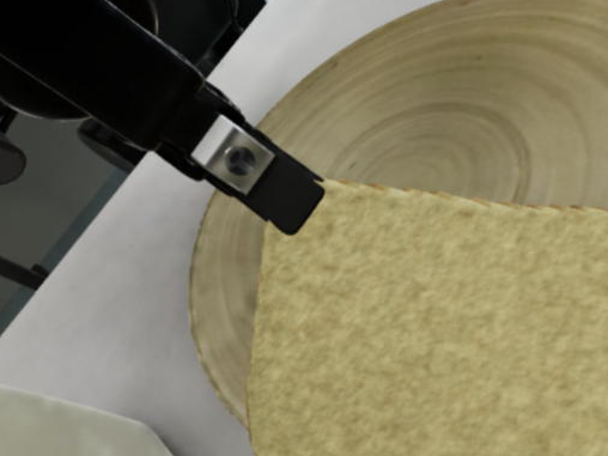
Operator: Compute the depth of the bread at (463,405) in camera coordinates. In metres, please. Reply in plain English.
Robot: Its depth is about 0.107 m.
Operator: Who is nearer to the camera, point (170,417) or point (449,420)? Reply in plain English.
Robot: Point (449,420) is in front.
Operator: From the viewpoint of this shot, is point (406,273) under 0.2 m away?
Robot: yes
